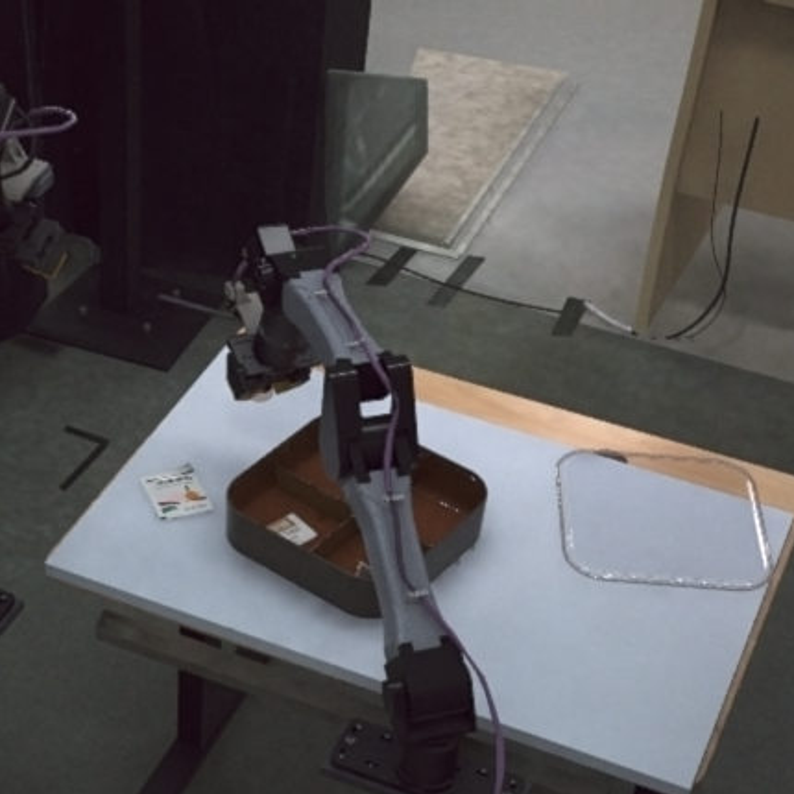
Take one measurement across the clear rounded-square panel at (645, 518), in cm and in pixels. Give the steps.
Real span ≈ 25.7 cm
Opposite edges: (559, 512), (766, 528)
Apparent span = √((766 - 559)² + (528 - 512)²) = 208 px
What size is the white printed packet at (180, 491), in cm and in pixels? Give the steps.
Real span ≈ 6.7 cm
Opposite edges: (151, 500), (200, 486)
Apparent span = √((200 - 151)² + (500 - 486)²) = 51 px
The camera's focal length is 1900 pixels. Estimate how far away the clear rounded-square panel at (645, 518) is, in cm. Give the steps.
Depth = focal length × real span / apparent span = 1900 × 25.7 / 208 = 234.8 cm
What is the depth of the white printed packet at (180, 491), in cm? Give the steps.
Depth = focal length × real span / apparent span = 1900 × 6.7 / 51 = 249.6 cm
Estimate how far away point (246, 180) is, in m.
3.705
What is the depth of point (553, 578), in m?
2.285
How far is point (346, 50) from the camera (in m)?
3.600
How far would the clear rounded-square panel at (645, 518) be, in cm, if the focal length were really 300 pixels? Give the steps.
Depth = focal length × real span / apparent span = 300 × 25.7 / 208 = 37.1 cm
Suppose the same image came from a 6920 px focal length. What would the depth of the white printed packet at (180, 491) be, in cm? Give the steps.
Depth = focal length × real span / apparent span = 6920 × 6.7 / 51 = 909.1 cm
